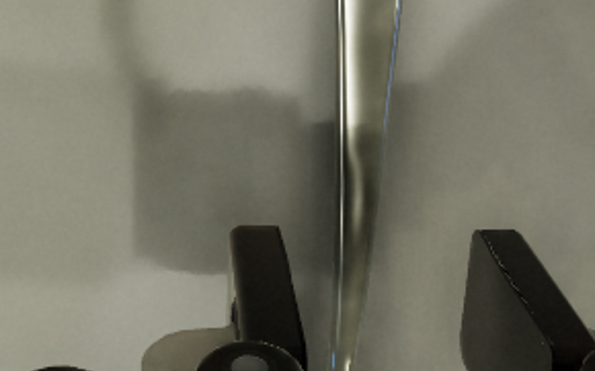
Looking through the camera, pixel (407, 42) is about 18.3 centimeters away.
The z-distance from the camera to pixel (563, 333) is 14.1 centimeters.
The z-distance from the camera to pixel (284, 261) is 15.5 centimeters.
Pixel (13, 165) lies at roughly 18.4 centimeters from the camera.
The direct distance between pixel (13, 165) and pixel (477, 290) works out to 7.6 centimeters.
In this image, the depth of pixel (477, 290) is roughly 16.9 centimeters.
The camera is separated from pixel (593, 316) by 20.3 centimeters.
